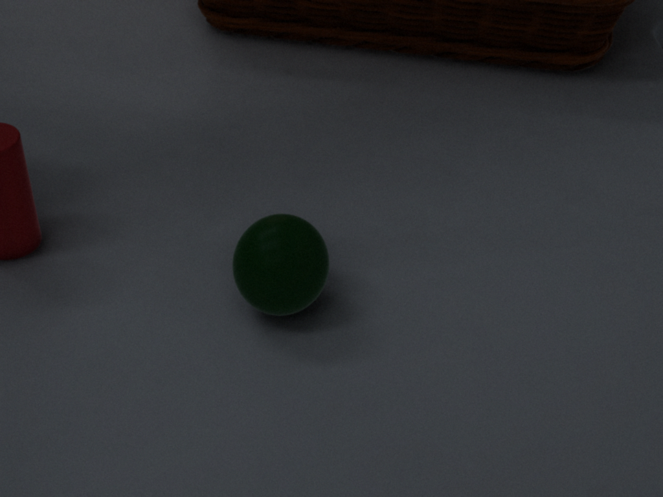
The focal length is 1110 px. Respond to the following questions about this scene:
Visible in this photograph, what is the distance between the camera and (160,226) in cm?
53.4

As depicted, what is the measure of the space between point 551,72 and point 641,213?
14.3 centimetres

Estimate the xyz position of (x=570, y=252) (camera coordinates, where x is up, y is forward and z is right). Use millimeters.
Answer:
(-2, 517, 112)

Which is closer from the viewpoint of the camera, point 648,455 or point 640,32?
point 648,455

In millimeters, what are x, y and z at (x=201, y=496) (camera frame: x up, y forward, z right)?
(-91, 404, -48)

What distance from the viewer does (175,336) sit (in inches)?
18.59

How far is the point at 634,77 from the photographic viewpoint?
0.646 m

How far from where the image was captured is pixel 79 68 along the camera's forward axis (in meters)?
0.658

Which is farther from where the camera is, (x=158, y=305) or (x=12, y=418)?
(x=158, y=305)

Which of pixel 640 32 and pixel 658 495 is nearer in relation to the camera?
pixel 658 495

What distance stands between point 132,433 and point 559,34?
34.7 cm

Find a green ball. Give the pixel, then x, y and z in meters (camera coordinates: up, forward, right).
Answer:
(295,270), at (-0.009, 0.454, -0.015)

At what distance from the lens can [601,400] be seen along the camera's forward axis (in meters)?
0.442

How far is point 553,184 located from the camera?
0.561m

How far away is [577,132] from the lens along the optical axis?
0.599m

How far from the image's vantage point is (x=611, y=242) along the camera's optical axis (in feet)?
1.713

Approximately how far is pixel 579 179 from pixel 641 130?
6.3 centimetres

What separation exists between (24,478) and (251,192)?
0.652ft
